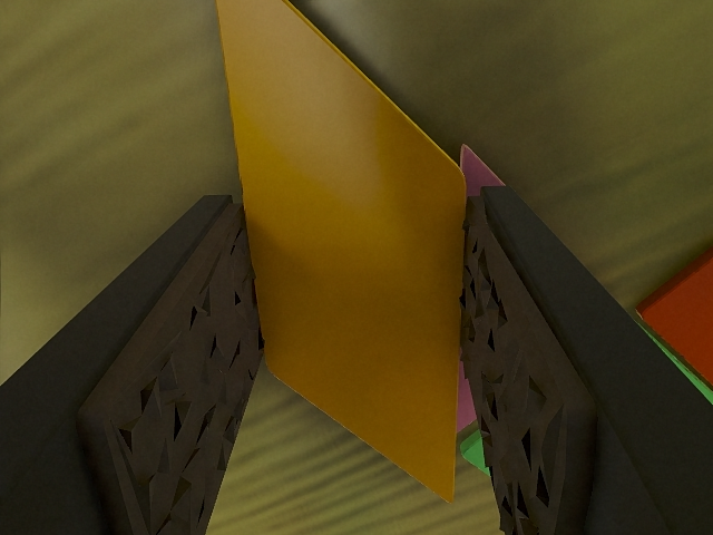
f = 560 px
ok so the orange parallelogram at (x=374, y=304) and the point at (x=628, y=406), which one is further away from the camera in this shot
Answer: The orange parallelogram at (x=374, y=304) is deeper.
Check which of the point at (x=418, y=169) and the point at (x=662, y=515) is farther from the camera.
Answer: The point at (x=418, y=169), it's more distant.
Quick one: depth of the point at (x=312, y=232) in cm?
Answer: Roughly 7.6 centimeters.
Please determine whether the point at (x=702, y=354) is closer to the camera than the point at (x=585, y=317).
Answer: No.
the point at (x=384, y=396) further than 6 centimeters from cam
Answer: Yes.
